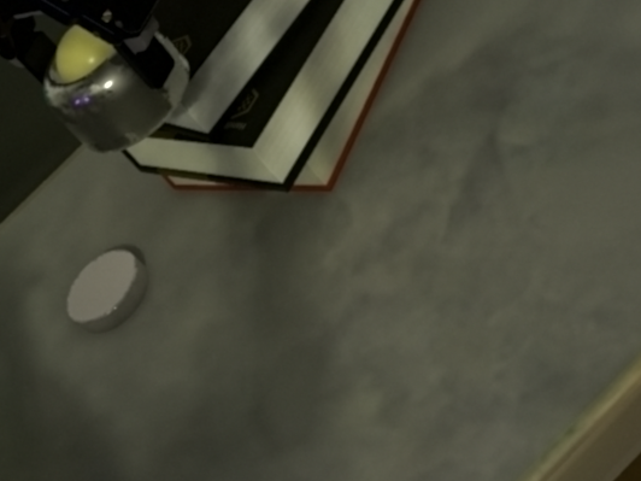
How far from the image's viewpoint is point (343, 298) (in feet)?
2.326

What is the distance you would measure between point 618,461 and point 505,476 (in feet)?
0.193

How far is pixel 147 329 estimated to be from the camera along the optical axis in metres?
0.785

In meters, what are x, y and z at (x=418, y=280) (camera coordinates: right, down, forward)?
(0.058, 0.023, 0.687)

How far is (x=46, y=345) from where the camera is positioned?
83.3 cm

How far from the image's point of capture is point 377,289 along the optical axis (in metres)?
0.699

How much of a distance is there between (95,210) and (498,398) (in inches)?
16.31

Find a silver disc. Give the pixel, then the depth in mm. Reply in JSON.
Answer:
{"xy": [103, 311], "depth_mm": 796}

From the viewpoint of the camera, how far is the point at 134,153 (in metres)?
0.817

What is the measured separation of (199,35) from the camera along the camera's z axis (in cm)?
72.4

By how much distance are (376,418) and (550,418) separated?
10.0 cm

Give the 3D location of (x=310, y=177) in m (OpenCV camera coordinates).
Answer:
(-0.007, -0.042, 0.772)

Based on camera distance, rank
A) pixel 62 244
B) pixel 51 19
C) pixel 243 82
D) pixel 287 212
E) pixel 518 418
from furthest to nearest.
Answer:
pixel 51 19 → pixel 62 244 → pixel 287 212 → pixel 243 82 → pixel 518 418

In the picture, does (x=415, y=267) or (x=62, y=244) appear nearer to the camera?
(x=415, y=267)

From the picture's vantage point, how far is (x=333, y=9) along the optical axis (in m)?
0.746

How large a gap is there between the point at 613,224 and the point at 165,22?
12.52 inches

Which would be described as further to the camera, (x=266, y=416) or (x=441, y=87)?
(x=441, y=87)

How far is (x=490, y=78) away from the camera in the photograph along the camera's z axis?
29.94 inches
